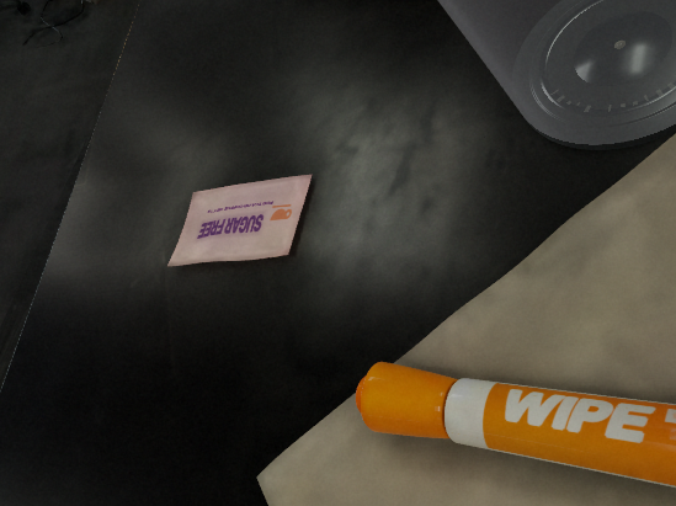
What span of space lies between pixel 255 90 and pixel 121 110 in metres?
0.097

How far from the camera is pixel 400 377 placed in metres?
0.176

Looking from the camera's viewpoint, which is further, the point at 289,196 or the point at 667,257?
the point at 289,196

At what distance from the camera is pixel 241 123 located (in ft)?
0.982

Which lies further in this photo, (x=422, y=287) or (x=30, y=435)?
(x=30, y=435)

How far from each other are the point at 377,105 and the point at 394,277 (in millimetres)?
76

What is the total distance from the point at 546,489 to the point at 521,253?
67 mm

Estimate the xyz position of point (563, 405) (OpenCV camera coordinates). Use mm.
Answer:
(50, 34, 151)

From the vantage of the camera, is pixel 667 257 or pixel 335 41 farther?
pixel 335 41

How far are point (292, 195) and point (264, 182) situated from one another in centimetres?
1.7

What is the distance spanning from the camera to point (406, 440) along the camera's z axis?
185 millimetres

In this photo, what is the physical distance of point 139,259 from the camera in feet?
0.962

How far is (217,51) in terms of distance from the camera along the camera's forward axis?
1.113ft

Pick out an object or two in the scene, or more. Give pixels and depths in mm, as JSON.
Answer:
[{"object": "pink packet", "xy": [214, 212], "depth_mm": 275}, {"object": "orange marker", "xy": [642, 452], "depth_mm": 138}]

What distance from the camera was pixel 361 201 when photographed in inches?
9.42

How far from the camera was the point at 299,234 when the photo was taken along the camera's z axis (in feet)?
0.814

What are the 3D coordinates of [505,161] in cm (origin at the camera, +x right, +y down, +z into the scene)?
(5.2, -2.9, 21.4)

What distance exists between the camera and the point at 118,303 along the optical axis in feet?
0.940
